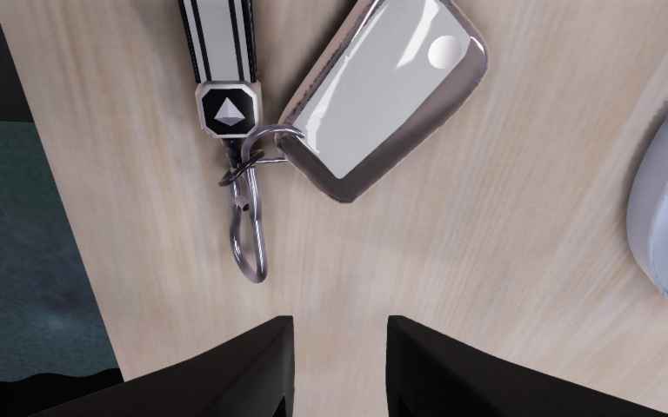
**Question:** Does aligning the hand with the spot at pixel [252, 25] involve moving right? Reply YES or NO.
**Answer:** NO

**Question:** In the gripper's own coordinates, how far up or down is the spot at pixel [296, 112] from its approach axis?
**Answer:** You'd move 3.8 centimetres up.

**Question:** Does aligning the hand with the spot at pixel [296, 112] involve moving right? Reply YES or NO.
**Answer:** NO

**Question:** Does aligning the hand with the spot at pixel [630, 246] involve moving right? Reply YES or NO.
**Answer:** YES

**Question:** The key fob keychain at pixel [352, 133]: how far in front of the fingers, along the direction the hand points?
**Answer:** Around 5.9 centimetres to go.

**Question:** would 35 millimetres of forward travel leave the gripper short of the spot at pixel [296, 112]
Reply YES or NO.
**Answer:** YES

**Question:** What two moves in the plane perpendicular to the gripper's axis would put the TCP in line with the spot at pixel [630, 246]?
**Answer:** Move 12.2 centimetres right and 1.9 centimetres down.

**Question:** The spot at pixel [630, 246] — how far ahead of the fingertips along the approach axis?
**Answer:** The spot at pixel [630, 246] is 10.4 centimetres ahead.

